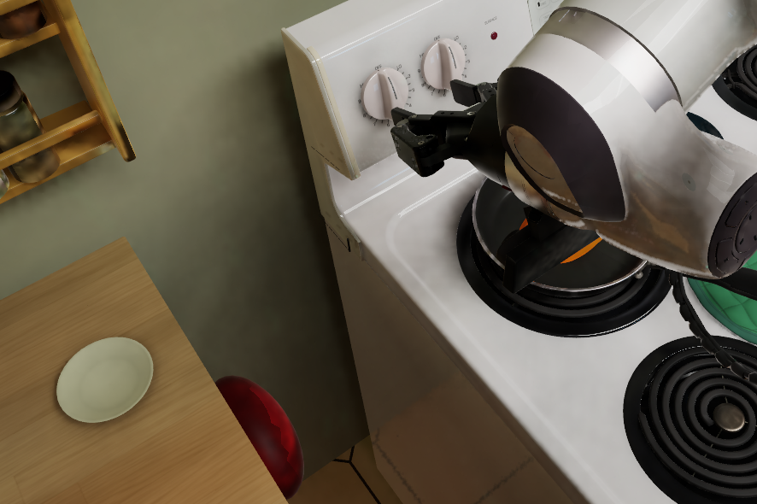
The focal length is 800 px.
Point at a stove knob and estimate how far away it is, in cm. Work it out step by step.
Location: (378, 84)
Edge pixels: (376, 118), (392, 68)
Span in pixels = sqrt((392 - 376)^2 + (118 - 68)^2) = 52 px
Physical span ≈ 5.2 cm
Distance from the camera = focal length * physical span / span in pixels = 800 * 5.2 / 52 = 80.0 cm
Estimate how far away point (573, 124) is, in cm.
40.9
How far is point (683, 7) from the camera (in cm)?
41.6
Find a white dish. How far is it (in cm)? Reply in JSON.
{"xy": [117, 385], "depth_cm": 79.9}
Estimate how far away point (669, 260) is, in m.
0.463
